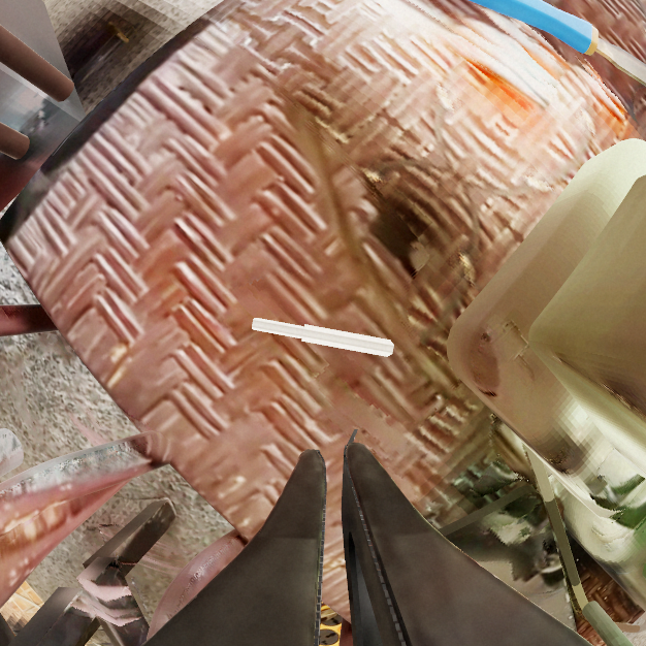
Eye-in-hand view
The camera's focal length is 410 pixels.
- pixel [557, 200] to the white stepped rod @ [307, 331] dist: 142 mm.
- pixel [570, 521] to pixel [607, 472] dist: 55 mm.
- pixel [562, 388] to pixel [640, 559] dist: 123 mm.
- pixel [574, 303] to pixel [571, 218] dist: 46 mm.
